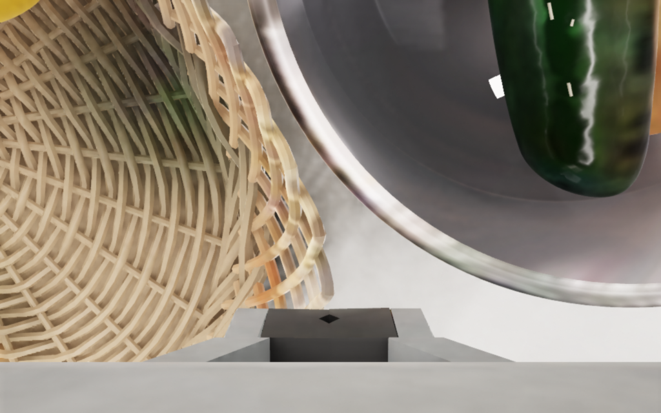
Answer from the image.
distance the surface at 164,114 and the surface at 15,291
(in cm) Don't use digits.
Eight centimetres

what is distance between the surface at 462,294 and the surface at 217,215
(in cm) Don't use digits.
Nine centimetres

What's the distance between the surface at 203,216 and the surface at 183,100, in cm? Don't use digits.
Four centimetres

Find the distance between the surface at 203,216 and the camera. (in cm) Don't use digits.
Twenty-four centimetres

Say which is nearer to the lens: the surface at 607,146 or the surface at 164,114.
The surface at 607,146

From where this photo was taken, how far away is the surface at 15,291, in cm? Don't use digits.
Twenty-six centimetres

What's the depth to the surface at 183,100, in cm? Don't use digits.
Twenty-four centimetres

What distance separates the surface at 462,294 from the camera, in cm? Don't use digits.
Twenty-six centimetres

